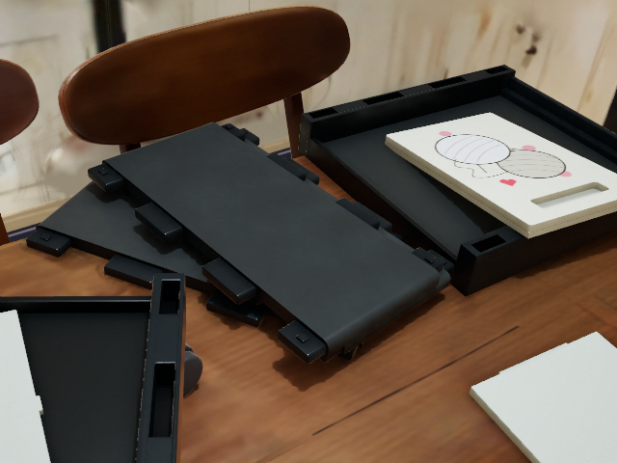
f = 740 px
[INFO] distance between the black side panel at x=202, y=179 and the cream panel at x=548, y=181 (m): 0.393
[INFO] the point at x=531, y=447 vs the cream panel at x=548, y=181 nearer: point at x=531, y=447
[INFO] lens-to-chair at x=252, y=72 distance (m): 1.060
[INFO] 3D dist the chair at x=252, y=72 to the point at x=596, y=155 (m): 0.488
[INFO] the black side panel at x=202, y=179 compared to the point at x=416, y=410, nearer: point at x=416, y=410
[INFO] the point at x=596, y=155 distance to camera (m): 1.005
